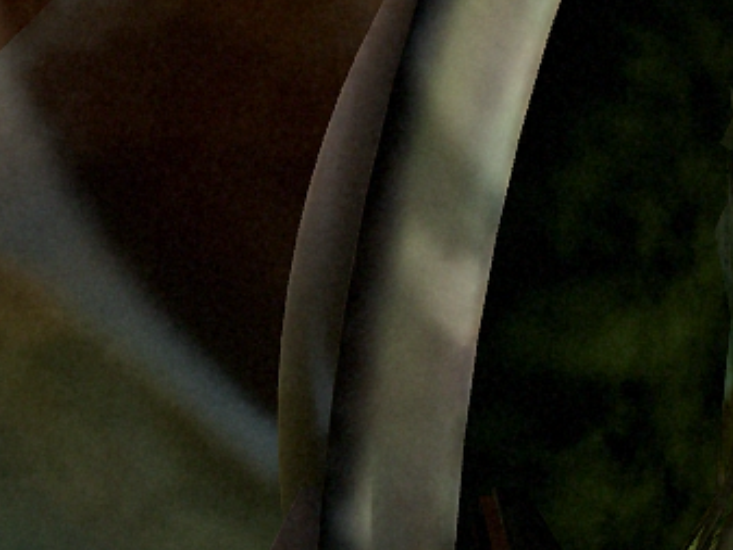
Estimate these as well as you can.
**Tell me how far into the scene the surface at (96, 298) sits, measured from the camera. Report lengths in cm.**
Looks like 28.9 centimetres.

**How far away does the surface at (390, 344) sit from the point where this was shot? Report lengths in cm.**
I'd estimate 9.2 centimetres.

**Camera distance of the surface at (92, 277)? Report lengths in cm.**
It's about 28.7 centimetres away.

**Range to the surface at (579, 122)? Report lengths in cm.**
Looks like 15.8 centimetres.

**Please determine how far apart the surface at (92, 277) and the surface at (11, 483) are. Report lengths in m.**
About 0.065 metres, straight-line.

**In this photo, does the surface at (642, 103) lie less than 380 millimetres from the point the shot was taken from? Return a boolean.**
true

